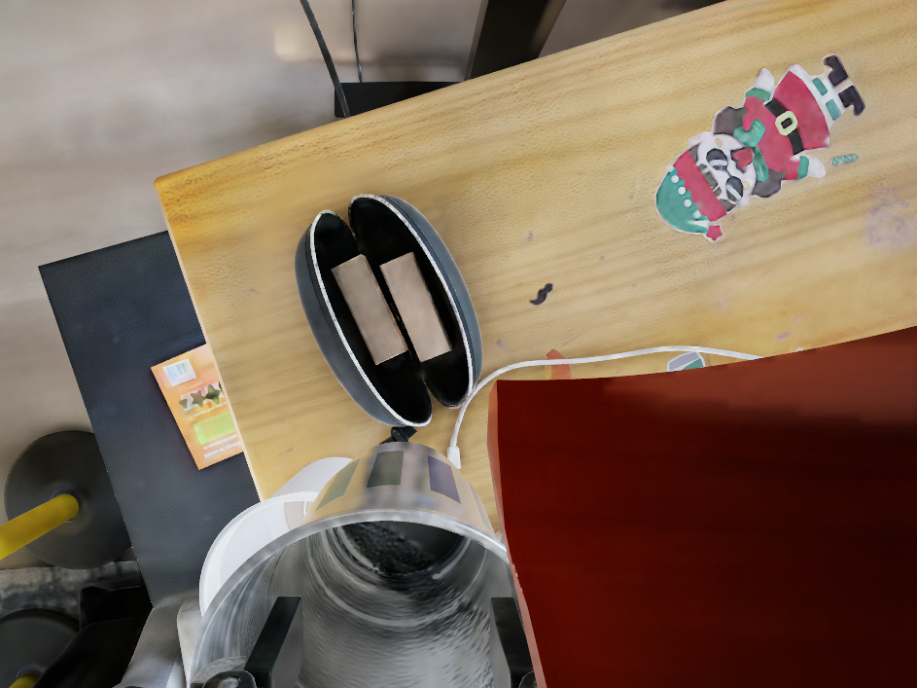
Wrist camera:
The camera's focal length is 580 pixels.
The lateral and vertical move bringing the gripper in line with the wooden block seen at (372, 302) is 0.026 metres left and 0.094 metres up.
The forward distance from the fingertips along the gripper's axis to the wooden block seen at (372, 302) is 0.248 metres.
The approach depth from the fingertips to the white charging cable seen at (452, 452) is about 0.267 metres.
